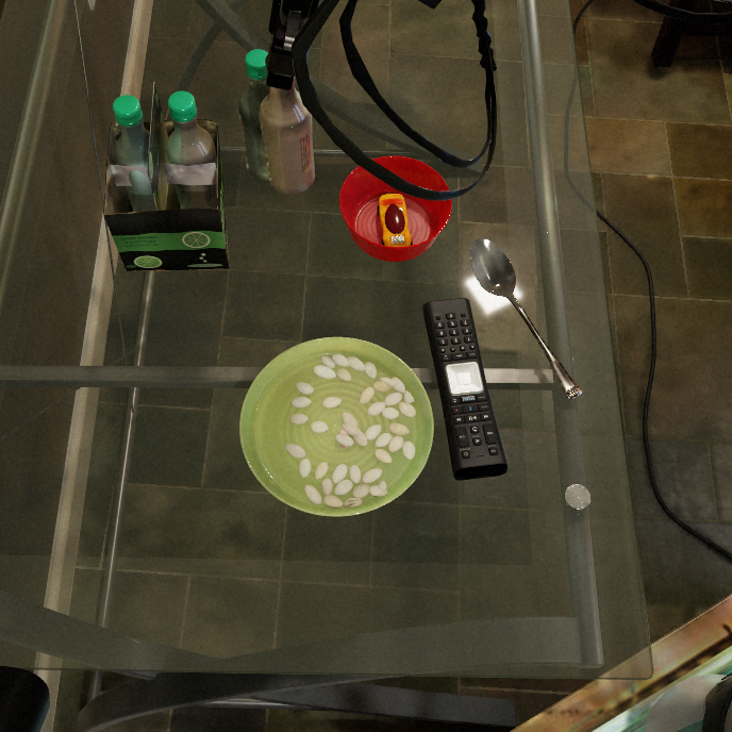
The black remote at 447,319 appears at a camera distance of 949 mm.
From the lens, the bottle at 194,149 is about 921 mm away.
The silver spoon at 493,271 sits 999 mm from the camera.
